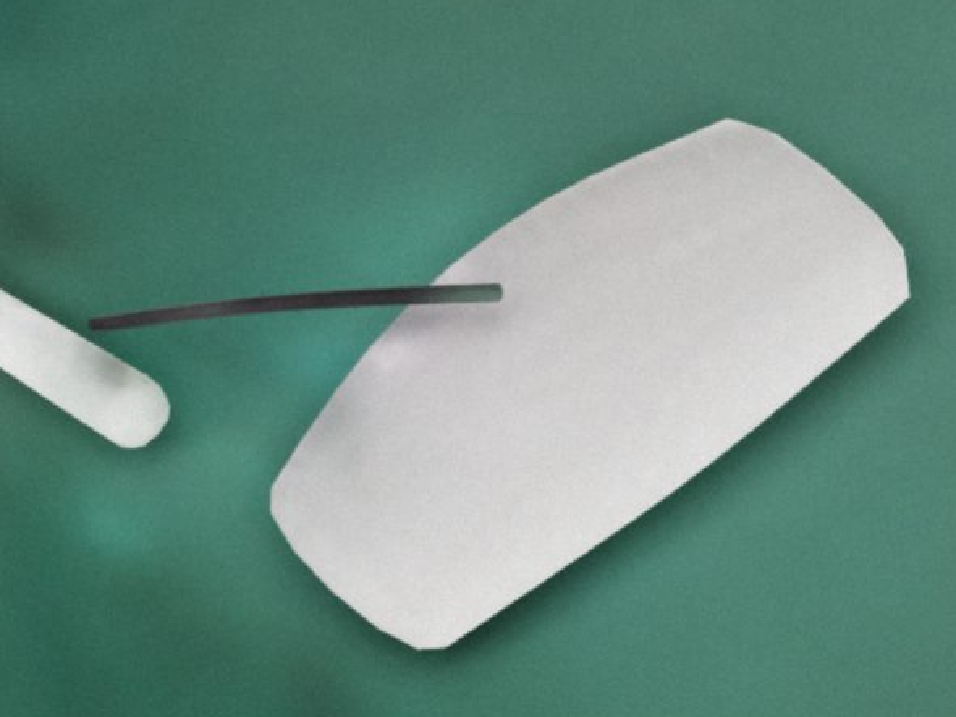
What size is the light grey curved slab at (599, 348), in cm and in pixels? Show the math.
Physical span ≈ 14.9 cm
Opposite edges: (312, 571), (829, 172)
Span in pixels = √((829 − 312)² + (571 − 172)²) = 653 px
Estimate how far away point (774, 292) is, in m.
0.231
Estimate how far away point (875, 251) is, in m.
0.242
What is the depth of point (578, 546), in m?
0.208
